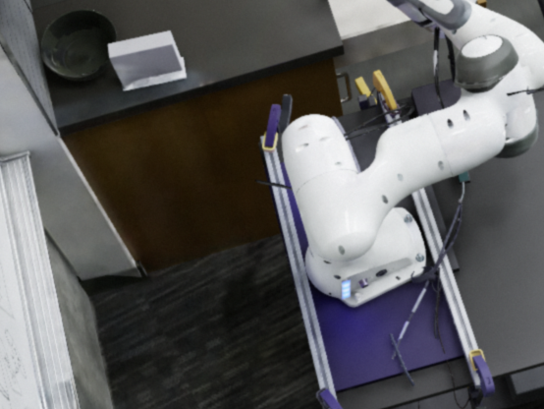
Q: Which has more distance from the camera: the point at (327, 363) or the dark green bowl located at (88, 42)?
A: the dark green bowl located at (88, 42)
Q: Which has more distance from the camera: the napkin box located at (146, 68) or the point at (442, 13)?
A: the napkin box located at (146, 68)
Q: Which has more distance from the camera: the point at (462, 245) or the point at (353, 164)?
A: the point at (462, 245)
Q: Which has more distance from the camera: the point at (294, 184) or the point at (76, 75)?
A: the point at (76, 75)
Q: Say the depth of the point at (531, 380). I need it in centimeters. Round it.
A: 303 centimetres
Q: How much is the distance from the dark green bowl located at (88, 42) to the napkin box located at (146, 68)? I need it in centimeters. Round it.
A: 17 centimetres
